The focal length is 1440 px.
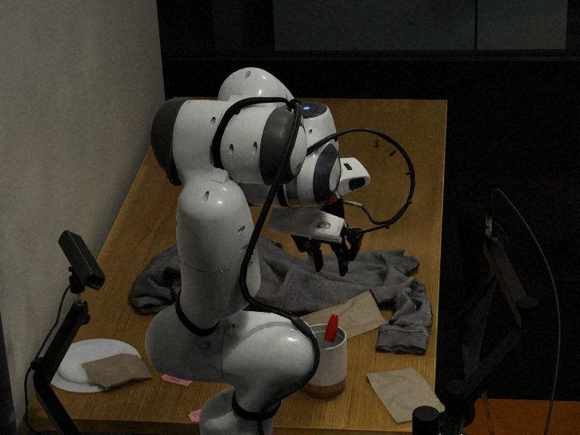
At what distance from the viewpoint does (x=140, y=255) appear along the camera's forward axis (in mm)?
3201

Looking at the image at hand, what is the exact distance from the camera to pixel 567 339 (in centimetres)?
429.0

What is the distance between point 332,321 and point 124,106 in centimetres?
118.2

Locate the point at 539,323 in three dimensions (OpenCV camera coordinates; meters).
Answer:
(0.757, 0.322, 4.375)

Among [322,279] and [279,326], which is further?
[322,279]

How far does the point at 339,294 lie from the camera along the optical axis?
297.1 cm

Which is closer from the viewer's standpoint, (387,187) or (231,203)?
(231,203)

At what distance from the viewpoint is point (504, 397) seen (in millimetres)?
4037

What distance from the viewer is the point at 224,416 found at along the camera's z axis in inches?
83.97

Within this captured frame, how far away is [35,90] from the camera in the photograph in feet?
9.377

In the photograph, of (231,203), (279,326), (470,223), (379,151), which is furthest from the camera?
(379,151)

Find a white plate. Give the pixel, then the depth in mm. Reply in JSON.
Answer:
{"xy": [75, 372], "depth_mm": 2773}

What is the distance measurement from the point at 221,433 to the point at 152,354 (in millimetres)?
158

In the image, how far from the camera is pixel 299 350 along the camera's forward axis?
2.063 m

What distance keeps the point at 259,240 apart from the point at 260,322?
1.009 meters

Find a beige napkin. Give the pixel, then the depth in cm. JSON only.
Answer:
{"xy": [404, 398], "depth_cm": 267.6}

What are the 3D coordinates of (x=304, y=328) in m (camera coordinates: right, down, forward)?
(0.021, 0.160, 2.070)

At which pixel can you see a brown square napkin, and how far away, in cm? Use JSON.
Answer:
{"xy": [104, 374], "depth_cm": 276.1}

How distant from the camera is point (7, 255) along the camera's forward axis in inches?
105.85

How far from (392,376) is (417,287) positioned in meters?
0.299
